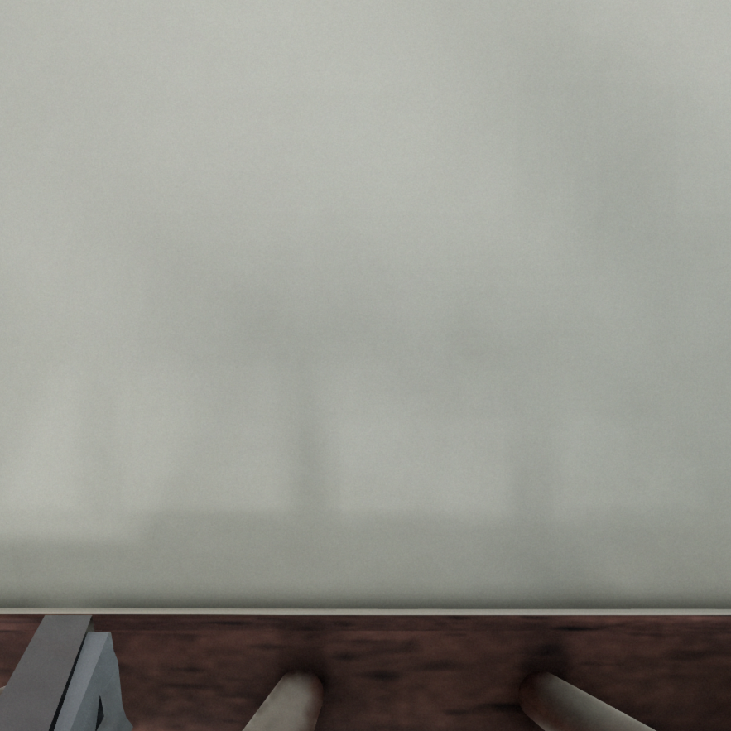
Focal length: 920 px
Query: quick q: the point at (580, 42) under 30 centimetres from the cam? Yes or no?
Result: Yes.
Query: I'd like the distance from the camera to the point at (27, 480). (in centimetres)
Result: 16.7
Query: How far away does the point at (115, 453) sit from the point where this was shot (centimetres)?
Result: 16.8
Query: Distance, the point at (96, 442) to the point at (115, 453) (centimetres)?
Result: 0.4
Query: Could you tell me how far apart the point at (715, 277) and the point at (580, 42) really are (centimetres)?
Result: 5.5
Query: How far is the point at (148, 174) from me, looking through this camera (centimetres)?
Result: 18.0
